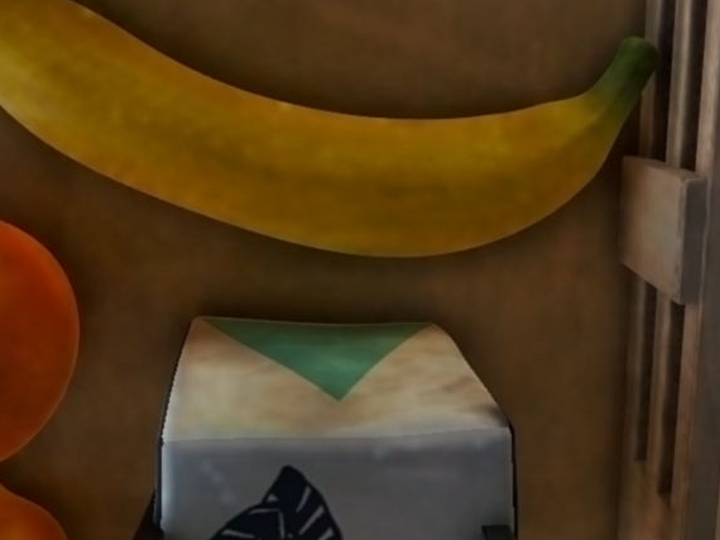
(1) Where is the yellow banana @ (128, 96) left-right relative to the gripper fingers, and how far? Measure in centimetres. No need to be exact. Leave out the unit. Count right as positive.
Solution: -5
